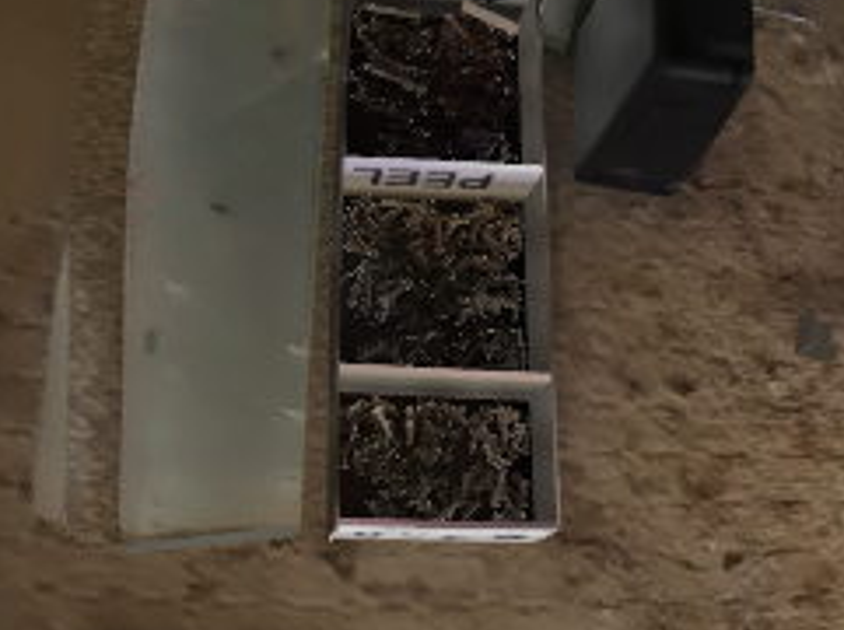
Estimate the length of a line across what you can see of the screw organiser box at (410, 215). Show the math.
Real span ≈ 10.5 cm
Opposite edges: (333, 215), (545, 215)
Span in pixels = 545 - 333 = 212 px
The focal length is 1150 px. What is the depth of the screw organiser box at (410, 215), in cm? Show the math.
Distance from the camera = focal length · real span / span in pixels = 1150 · 10.5 / 212 = 57.0 cm
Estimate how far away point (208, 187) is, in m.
0.503
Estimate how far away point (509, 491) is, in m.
0.534
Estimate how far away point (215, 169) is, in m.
0.507
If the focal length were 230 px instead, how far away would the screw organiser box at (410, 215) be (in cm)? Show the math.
Distance from the camera = focal length · real span / span in pixels = 230 · 10.5 / 212 = 11.4 cm
